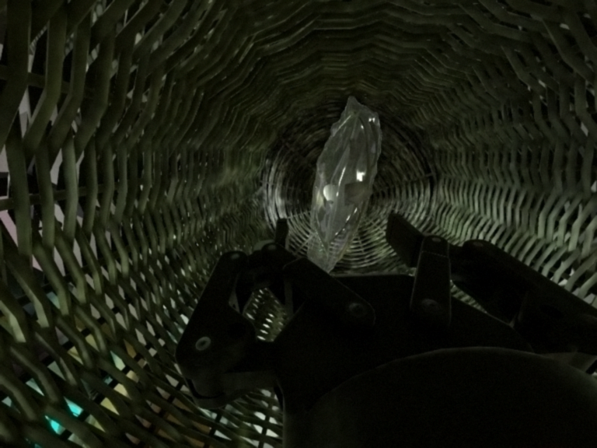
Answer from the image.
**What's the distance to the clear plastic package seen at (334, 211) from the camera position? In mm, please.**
189 millimeters

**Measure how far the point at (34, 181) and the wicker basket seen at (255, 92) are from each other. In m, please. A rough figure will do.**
0.10 meters

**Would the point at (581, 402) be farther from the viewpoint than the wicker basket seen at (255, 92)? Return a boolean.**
false

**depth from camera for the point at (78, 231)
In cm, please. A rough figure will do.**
8 centimeters

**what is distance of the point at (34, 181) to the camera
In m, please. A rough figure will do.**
0.06 meters

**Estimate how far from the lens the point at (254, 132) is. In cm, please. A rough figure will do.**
17 centimeters

